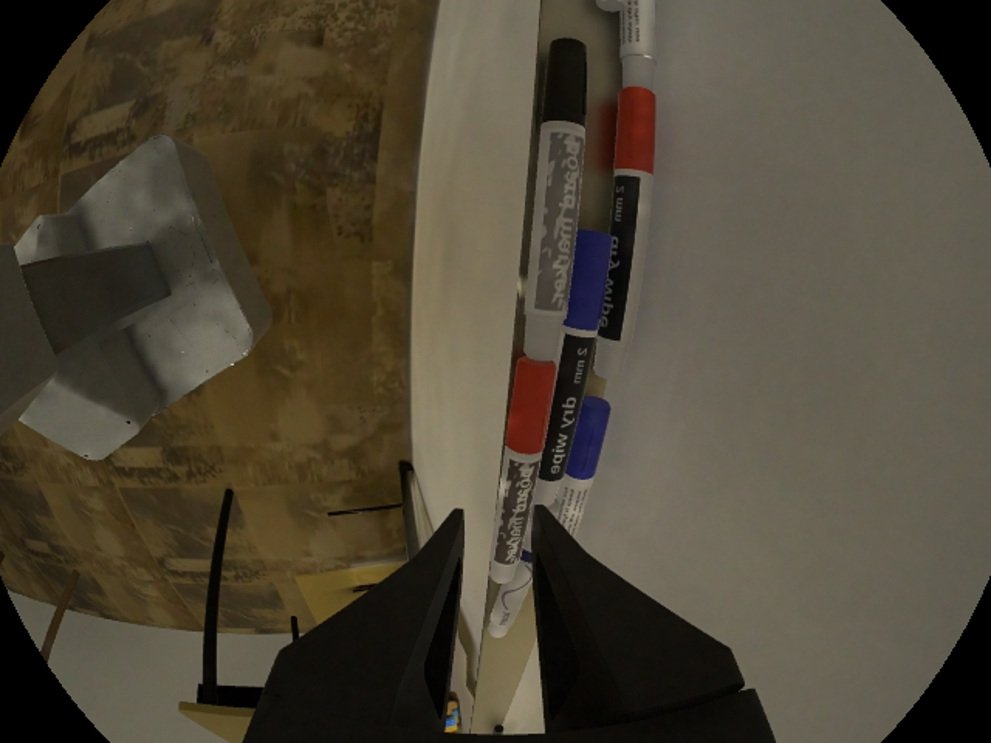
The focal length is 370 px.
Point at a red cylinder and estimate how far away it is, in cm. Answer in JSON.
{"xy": [525, 395], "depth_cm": 15.3}
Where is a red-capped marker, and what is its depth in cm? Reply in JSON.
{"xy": [524, 483], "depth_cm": 16.7}
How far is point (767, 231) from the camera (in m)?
0.095
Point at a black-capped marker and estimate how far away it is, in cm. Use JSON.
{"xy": [561, 194], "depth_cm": 12.5}
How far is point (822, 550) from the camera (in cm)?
7.6
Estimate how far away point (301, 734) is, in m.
0.025
